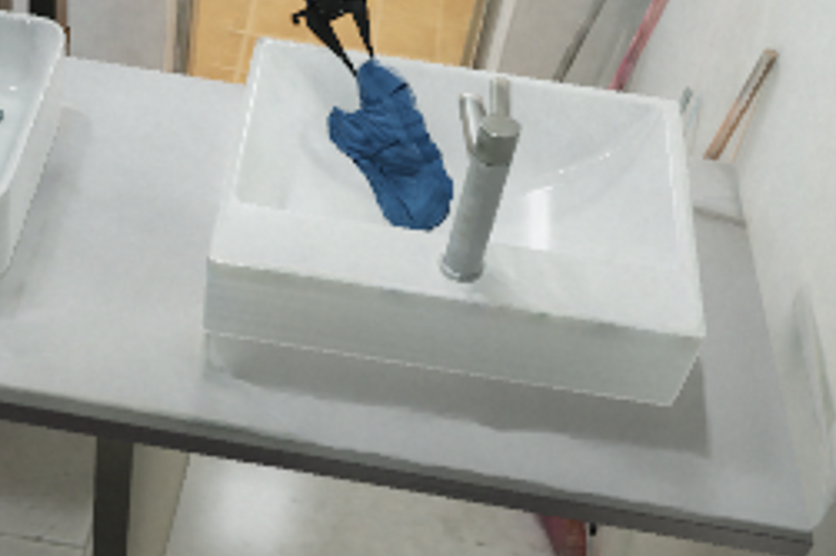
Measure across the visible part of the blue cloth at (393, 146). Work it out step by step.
Real size ≈ 17.1 cm
Opposite edges: (360, 98), (444, 219)
Apparent size = √((444 − 360)² + (219 − 98)²) = 147 px
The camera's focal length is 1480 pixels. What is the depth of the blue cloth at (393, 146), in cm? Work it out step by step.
Depth = focal length × real size / apparent size = 1480 × 17.1 / 147 = 172.2 cm
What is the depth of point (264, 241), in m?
1.61
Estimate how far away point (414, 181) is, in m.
1.69
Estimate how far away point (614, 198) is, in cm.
181.2
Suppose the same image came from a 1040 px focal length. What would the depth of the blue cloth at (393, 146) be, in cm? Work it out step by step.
Depth = focal length × real size / apparent size = 1040 × 17.1 / 147 = 121.0 cm
